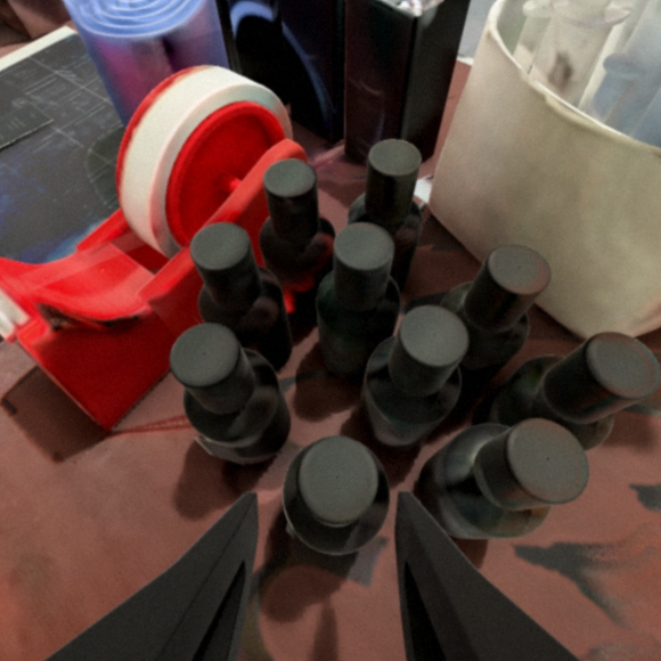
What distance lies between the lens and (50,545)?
17.7cm

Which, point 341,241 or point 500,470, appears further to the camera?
point 341,241

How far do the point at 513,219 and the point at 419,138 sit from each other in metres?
0.099

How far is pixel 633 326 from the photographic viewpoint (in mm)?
190

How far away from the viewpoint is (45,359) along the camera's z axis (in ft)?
0.461

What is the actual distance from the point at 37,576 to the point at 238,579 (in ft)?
0.439

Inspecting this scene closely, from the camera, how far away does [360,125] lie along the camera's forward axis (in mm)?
248

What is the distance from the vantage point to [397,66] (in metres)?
0.200

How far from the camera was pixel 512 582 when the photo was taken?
17.1cm

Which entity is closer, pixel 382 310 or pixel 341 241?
pixel 341 241

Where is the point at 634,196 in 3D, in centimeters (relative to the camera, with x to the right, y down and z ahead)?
(10.2, -4.6, 13.7)

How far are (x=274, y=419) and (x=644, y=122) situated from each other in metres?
0.168

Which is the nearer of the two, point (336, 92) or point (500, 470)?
point (500, 470)

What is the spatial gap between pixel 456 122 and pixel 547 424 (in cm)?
14.8

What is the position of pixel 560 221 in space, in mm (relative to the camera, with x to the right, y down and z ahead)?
(92, -44, 163)

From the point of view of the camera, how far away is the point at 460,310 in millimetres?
159

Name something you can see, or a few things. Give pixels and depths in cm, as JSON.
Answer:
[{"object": "white tape roll", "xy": [169, 157], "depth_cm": 15.3}]

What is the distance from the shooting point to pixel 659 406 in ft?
0.661
